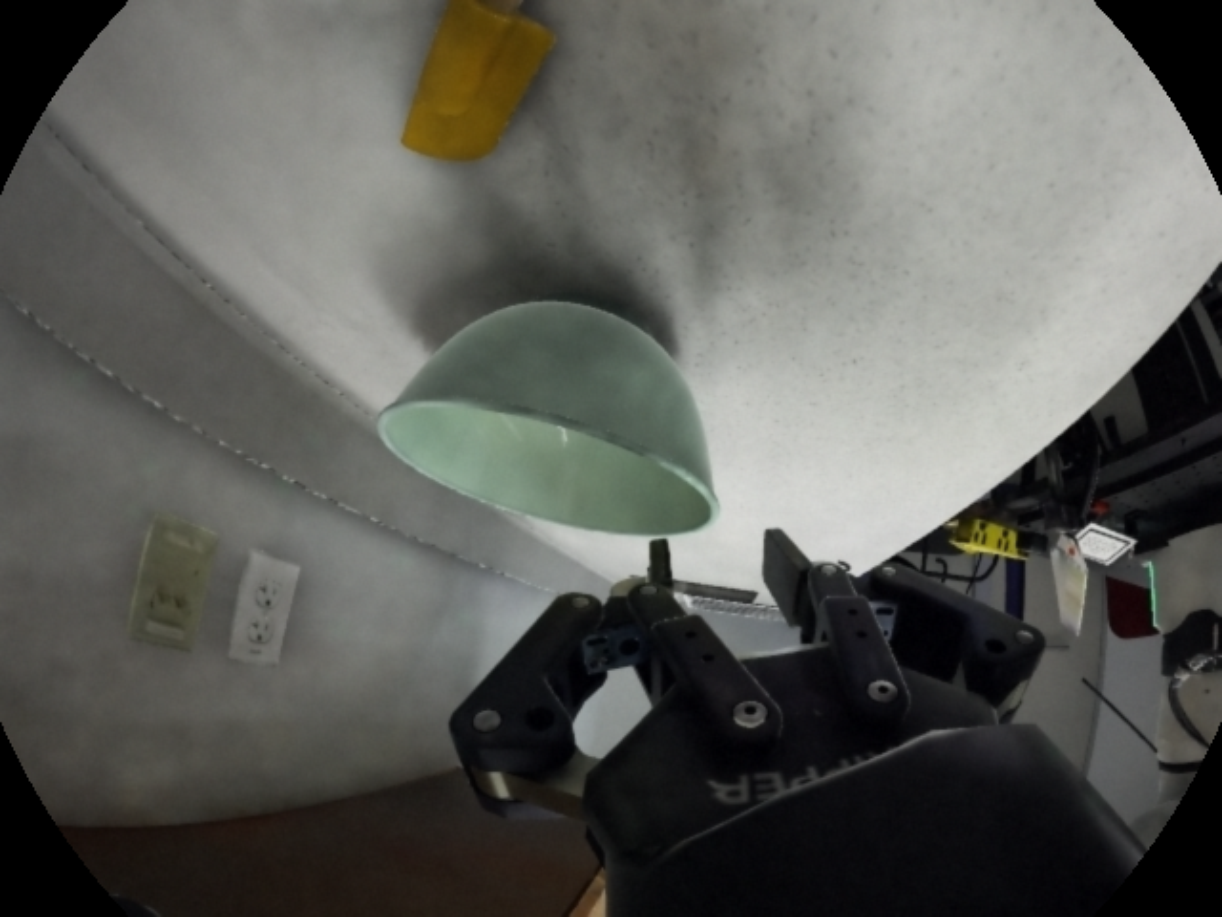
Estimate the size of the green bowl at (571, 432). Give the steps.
Physical size ≈ 11.6 cm
Edges: (423, 366), (707, 448)
Size in pixels = √((707 − 423)² + (448 − 366)²) = 296 px
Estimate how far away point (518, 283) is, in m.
0.212
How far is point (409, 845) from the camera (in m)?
0.378
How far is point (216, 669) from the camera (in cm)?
28.8
